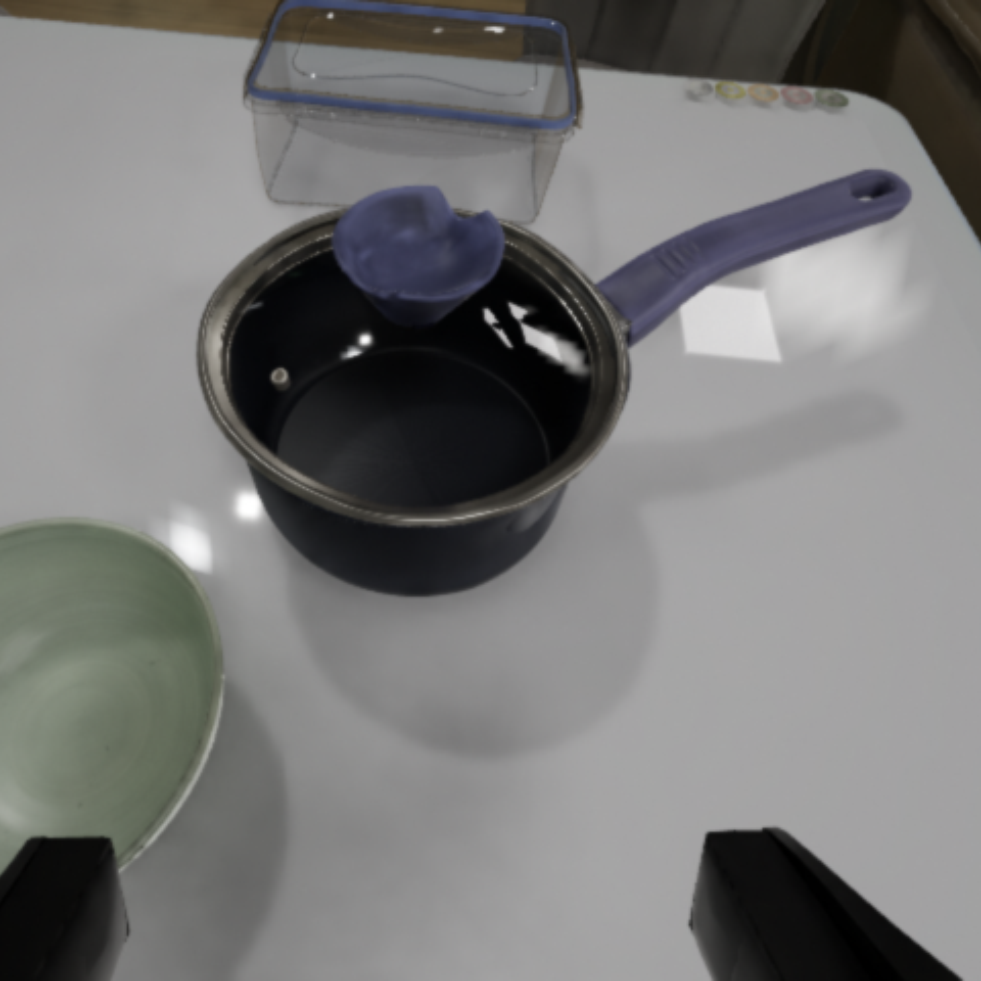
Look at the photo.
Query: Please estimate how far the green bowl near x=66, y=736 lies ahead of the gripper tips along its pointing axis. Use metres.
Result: Approximately 0.132 m.
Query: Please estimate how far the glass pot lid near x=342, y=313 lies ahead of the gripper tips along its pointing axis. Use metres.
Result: Approximately 0.162 m.
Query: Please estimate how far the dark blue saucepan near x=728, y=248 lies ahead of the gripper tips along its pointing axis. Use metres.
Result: Approximately 0.214 m.
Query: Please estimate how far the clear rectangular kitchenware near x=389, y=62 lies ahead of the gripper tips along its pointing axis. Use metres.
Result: Approximately 0.365 m.
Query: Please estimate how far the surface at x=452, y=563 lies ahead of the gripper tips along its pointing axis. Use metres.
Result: Approximately 0.153 m.
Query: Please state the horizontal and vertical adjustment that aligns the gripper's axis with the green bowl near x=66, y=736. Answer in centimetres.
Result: Left 13.8 cm and down 7.4 cm.
